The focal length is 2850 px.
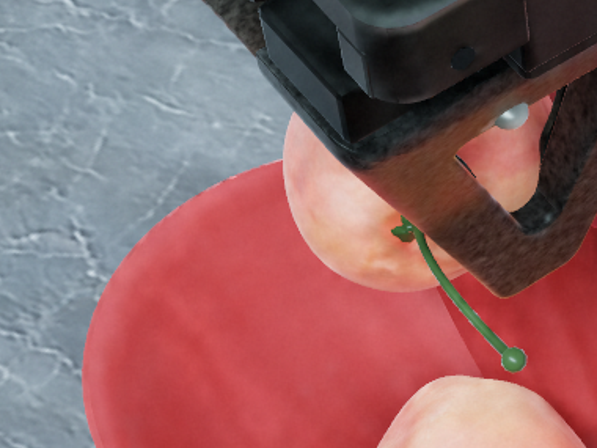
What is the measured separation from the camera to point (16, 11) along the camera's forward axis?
0.57 m

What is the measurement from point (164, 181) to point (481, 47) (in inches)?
8.72

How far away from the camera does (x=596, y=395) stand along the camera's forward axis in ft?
1.63

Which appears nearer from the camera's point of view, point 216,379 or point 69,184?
point 216,379

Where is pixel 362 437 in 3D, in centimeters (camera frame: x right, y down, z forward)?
(1.1, 3.6, 47.3)

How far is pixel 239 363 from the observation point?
46.2 centimetres

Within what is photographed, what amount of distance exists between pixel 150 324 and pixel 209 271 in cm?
1.7

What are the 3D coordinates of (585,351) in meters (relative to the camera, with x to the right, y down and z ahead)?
(0.050, 0.022, 0.498)

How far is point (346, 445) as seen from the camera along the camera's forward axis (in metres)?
0.47

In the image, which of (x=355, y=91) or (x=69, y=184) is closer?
(x=355, y=91)

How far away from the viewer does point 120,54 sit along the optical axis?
56.2 centimetres

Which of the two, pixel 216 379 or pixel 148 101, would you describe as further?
pixel 148 101

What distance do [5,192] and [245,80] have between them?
55mm

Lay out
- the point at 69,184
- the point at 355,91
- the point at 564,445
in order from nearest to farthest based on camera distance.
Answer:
the point at 355,91 < the point at 564,445 < the point at 69,184

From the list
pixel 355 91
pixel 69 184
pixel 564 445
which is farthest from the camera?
pixel 69 184

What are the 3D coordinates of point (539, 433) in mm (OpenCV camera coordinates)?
(37, 32, 441)

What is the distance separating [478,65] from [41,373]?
197 mm

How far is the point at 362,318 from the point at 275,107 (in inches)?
3.42

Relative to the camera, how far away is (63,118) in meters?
0.55

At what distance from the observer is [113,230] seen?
1.733 feet

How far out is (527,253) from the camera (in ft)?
1.32

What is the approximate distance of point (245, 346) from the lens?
1.522 ft

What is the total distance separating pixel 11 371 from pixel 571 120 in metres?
0.15
